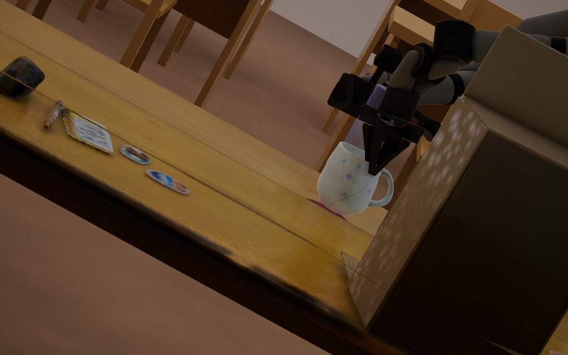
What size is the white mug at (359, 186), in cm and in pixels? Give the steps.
Real size ≈ 12.5 cm
Edge pixels: (323, 168), (389, 201)
Apparent size = √((389 - 323)² + (201 - 168)²) = 74 px
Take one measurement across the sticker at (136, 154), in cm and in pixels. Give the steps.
Real size ≈ 4.8 cm
Edge pixels: (118, 146), (150, 161)
Apparent size = √((150 - 118)² + (161 - 146)²) = 35 px
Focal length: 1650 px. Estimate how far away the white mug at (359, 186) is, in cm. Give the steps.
Depth = focal length · real size / apparent size = 1650 · 12.5 / 74 = 278.7 cm
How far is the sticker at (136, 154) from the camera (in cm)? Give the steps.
Depth = focal length · real size / apparent size = 1650 · 4.8 / 35 = 226.3 cm
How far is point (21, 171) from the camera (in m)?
2.542
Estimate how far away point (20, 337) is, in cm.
361.1
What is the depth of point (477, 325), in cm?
209.3
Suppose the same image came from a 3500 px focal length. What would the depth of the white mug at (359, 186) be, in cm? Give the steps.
Depth = focal length · real size / apparent size = 3500 · 12.5 / 74 = 591.2 cm
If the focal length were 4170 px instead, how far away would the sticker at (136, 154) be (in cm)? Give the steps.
Depth = focal length · real size / apparent size = 4170 · 4.8 / 35 = 571.9 cm
